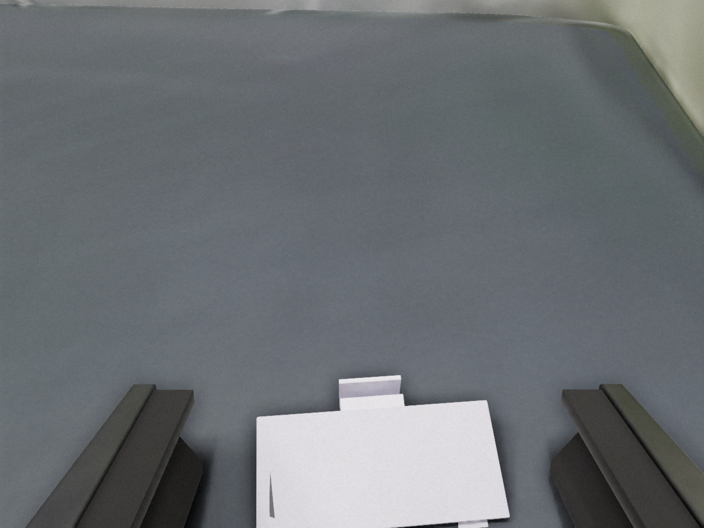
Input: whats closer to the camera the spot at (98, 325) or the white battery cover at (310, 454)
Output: Closer: the white battery cover at (310, 454)
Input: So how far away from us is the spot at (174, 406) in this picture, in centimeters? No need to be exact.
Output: It's about 10 cm away.
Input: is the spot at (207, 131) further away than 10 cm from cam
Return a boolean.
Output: True
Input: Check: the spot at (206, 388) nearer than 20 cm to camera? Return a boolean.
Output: True
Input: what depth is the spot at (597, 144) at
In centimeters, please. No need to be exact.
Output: 21 cm.
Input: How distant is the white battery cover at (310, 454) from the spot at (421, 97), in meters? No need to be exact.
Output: Approximately 0.16 m.
